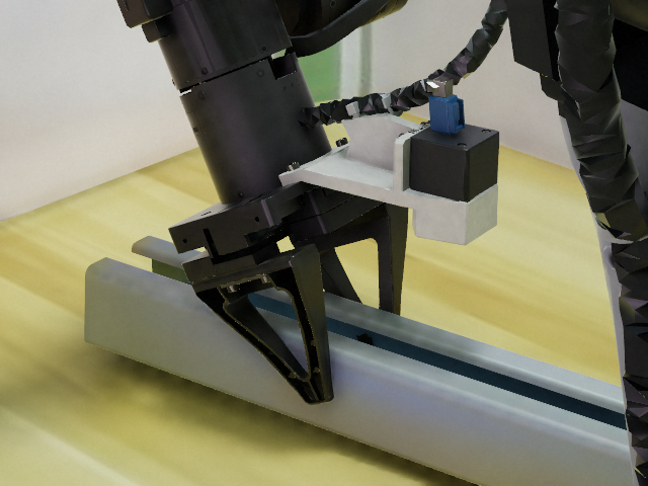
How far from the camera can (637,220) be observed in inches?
14.10

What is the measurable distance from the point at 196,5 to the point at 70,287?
0.787 ft

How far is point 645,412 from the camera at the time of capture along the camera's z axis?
1.264 feet

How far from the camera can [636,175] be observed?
0.353 metres

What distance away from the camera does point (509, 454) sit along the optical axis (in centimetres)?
82.7

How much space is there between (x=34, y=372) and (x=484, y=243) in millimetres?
277

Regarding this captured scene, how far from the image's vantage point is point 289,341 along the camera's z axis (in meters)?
0.878

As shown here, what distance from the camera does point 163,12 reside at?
0.848 metres

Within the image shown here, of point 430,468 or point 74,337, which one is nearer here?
point 430,468

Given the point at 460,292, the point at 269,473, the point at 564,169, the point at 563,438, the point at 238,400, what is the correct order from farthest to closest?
the point at 564,169 > the point at 460,292 > the point at 238,400 > the point at 269,473 > the point at 563,438

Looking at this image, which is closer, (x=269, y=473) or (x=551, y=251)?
(x=269, y=473)

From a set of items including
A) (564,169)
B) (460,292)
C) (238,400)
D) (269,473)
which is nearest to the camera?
(269,473)

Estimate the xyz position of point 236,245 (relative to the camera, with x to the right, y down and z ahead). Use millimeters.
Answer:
(-39, 1, 846)

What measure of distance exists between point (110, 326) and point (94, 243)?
15.2 centimetres

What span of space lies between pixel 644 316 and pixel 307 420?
0.520 meters

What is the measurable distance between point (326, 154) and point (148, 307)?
0.405 ft

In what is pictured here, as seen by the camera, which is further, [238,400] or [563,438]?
[238,400]

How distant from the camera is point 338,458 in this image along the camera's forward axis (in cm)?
87.8

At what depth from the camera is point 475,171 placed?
81.4 centimetres

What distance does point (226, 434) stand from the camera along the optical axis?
35.28 inches

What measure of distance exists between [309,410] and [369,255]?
20.1 centimetres

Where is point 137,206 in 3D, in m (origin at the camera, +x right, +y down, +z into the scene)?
(-0.110, -0.022, 1.128)

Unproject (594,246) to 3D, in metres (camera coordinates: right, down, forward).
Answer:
(0.153, 0.002, 1.079)
